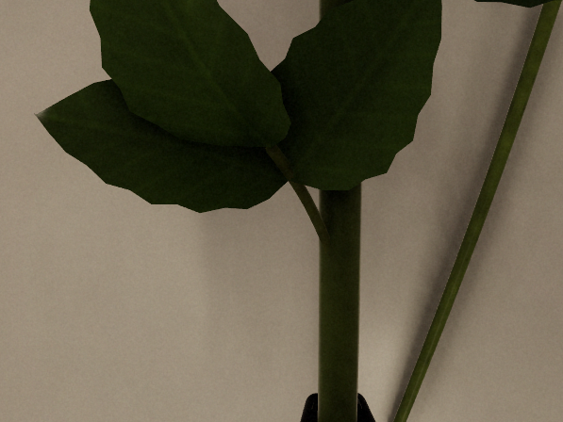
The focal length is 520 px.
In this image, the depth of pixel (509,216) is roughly 18.9 cm.
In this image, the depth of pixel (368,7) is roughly 6.2 cm.
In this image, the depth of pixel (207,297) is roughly 20.7 cm.
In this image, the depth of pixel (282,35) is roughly 20.0 cm.
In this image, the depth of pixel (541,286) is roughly 18.8 cm.
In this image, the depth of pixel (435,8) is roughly 5.8 cm.
